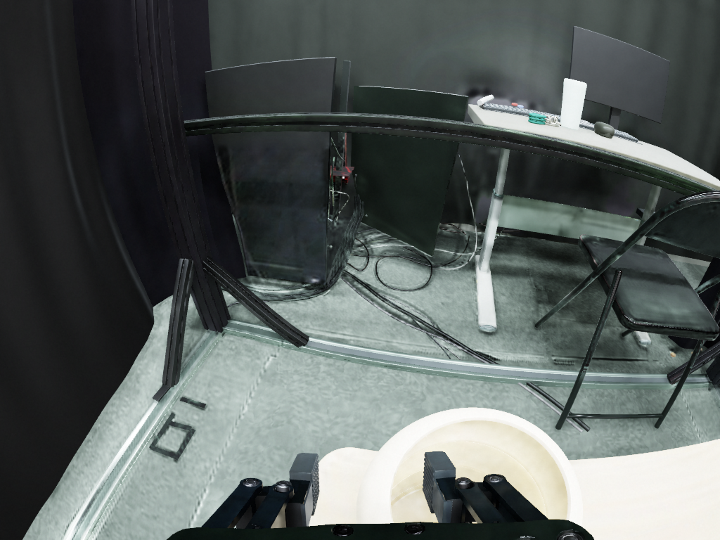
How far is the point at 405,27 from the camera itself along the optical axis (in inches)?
50.07

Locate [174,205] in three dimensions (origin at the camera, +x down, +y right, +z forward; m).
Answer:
(-0.182, -0.525, 0.836)

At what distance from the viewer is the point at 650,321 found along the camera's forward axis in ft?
1.88

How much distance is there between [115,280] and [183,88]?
0.66m

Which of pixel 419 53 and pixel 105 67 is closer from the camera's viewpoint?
pixel 105 67

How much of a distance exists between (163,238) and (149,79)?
0.61 metres

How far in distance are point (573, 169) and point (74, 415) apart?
226.3 cm

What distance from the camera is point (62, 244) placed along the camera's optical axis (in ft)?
1.98

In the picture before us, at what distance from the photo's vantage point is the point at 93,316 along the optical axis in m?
0.70

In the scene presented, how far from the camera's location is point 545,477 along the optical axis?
130mm

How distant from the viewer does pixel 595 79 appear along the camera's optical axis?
1021 millimetres

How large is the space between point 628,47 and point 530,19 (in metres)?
0.48

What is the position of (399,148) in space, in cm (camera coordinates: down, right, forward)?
(-53.4, 17.1, 139.8)

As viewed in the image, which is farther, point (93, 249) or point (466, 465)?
point (93, 249)

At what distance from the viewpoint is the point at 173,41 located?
0.63 m

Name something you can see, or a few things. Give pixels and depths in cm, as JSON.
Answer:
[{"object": "folding chair", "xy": [648, 284], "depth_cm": 68.5}, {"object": "white tumbler", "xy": [573, 108], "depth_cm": 86.1}]

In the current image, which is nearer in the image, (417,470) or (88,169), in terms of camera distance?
(417,470)

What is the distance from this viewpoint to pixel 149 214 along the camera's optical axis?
1001 mm
